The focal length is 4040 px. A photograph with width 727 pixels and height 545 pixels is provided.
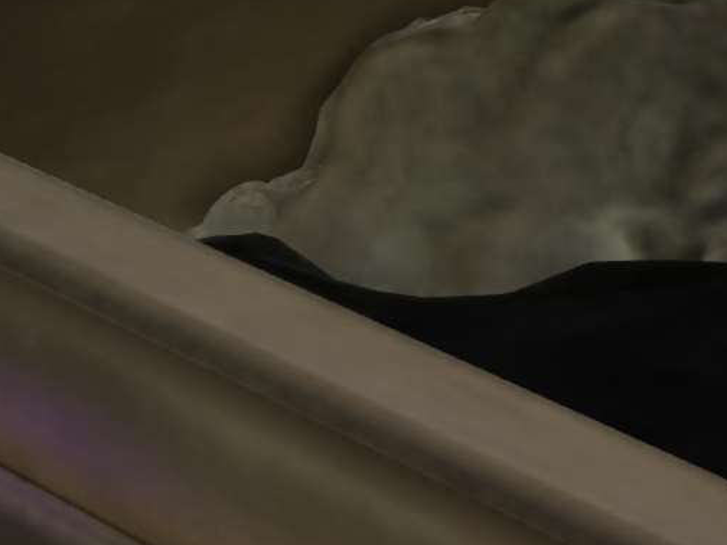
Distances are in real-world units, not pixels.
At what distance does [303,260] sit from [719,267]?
0.318ft

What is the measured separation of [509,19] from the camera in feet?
3.31

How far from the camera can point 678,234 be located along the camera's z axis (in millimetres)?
971

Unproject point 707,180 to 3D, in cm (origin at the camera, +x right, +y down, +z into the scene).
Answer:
(8.3, -2.2, 97.6)

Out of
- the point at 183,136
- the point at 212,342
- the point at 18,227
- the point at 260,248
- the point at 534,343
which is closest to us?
the point at 212,342

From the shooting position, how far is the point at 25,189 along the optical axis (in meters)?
0.57

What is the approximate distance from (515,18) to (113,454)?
45.2 centimetres

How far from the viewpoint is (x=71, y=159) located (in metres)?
0.96

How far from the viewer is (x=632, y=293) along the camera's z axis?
86.5cm

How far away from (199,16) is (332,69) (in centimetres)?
4.6

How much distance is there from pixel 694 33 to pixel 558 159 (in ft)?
0.17

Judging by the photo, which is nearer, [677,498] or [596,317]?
[677,498]

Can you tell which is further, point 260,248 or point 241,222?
point 241,222

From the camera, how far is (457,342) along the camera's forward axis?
84.3cm

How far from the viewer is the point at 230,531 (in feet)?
1.81

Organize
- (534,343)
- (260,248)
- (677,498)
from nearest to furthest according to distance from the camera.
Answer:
(677,498) < (534,343) < (260,248)

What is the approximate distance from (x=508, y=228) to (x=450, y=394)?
471mm

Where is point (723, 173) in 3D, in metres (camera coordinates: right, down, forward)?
(0.087, -0.024, 0.976)

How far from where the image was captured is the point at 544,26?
3.317ft

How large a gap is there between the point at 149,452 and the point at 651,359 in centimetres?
27.6

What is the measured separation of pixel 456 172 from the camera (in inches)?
38.51

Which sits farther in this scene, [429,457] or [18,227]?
[18,227]

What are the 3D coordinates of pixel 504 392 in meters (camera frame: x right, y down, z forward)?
(0.017, 0.015, 0.496)
